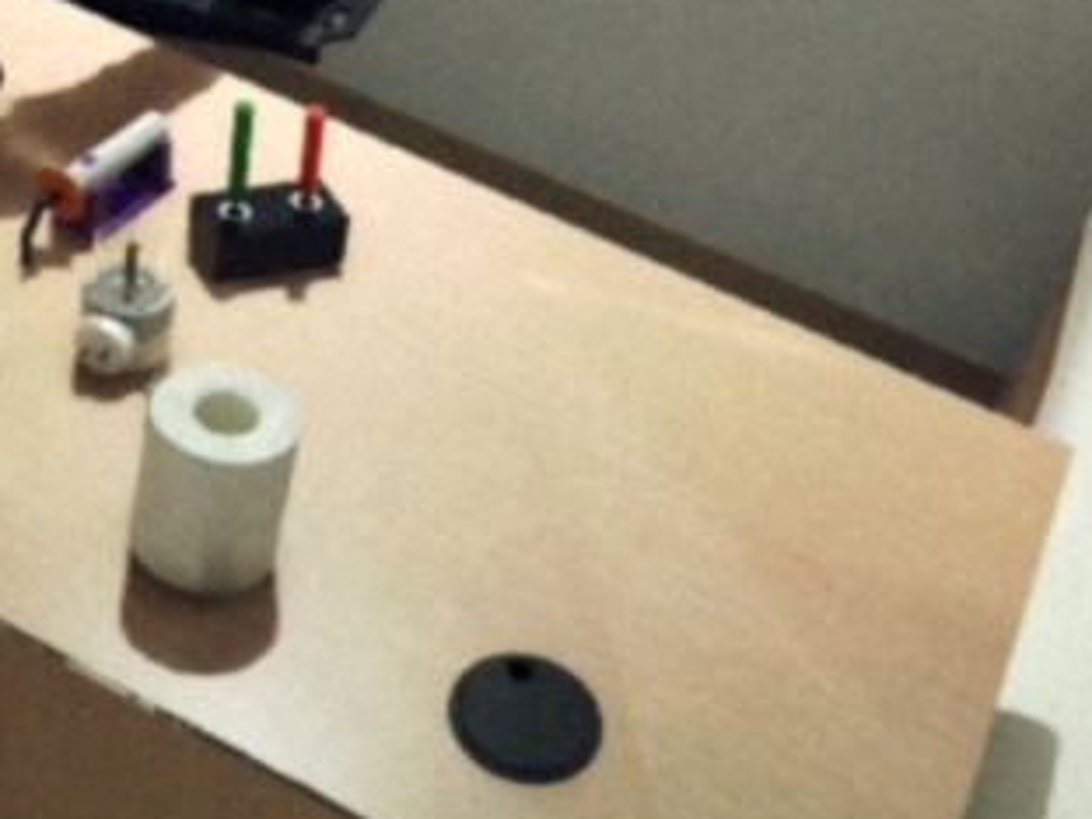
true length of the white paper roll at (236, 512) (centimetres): 12.0
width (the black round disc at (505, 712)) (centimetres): 7.0
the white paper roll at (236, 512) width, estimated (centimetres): 7.9
